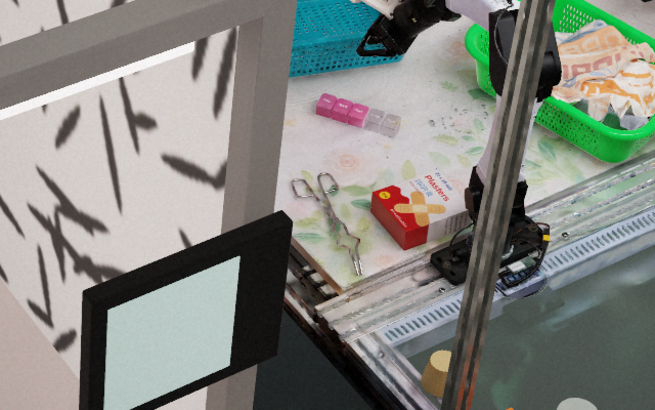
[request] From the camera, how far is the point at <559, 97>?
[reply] Around 375 centimetres.
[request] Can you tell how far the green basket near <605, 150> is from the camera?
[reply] Around 376 centimetres.
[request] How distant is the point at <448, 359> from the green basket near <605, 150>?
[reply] Around 59 centimetres.
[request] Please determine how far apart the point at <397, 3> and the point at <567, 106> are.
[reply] Around 34 centimetres.
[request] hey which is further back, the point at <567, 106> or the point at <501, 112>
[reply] The point at <567, 106>.
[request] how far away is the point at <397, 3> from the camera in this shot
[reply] Around 365 centimetres.
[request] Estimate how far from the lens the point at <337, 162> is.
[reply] Around 373 centimetres.
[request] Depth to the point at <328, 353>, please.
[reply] Around 351 centimetres.
